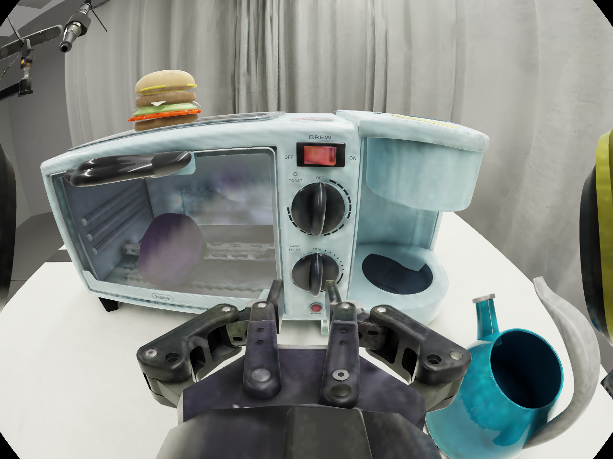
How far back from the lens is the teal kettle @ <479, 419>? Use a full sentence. The teal kettle @ <479, 419> lies at roughly 106 millimeters from the camera.
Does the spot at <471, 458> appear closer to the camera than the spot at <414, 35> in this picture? Yep
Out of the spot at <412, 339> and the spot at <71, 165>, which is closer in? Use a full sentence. Between the spot at <412, 339> and the spot at <71, 165>, the lens is nearest to the spot at <412, 339>.
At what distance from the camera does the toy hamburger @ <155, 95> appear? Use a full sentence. The depth at the toy hamburger @ <155, 95> is 184 millimeters.
